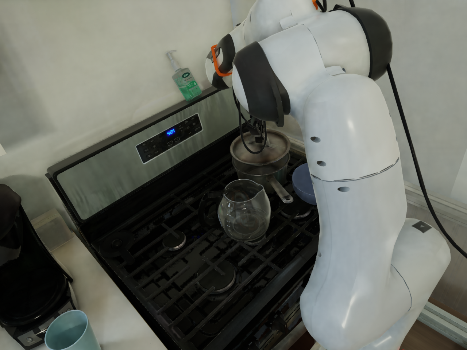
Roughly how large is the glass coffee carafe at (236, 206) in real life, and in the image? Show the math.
Real span ≈ 19.6 cm
Opposite edges: (205, 193), (269, 221)
Span in pixels = √((269 − 205)² + (221 − 193)²) = 70 px
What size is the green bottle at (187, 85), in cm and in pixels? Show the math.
Real span ≈ 10.9 cm
Opposite edges: (178, 69), (194, 97)
Span in pixels = √((194 − 178)² + (97 − 69)²) = 32 px
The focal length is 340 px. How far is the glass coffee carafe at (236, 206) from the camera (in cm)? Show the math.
Depth = focal length × real span ÷ span in pixels = 340 × 19.6 ÷ 70 = 95.2 cm
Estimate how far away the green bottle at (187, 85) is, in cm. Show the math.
Depth = focal length × real span ÷ span in pixels = 340 × 10.9 ÷ 32 = 115.8 cm
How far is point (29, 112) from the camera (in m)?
0.936
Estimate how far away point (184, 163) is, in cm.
122.7
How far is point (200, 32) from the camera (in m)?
1.219
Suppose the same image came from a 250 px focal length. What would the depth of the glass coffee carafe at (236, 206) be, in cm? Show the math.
Depth = focal length × real span ÷ span in pixels = 250 × 19.6 ÷ 70 = 70.0 cm
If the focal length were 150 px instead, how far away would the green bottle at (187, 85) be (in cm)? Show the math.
Depth = focal length × real span ÷ span in pixels = 150 × 10.9 ÷ 32 = 51.1 cm
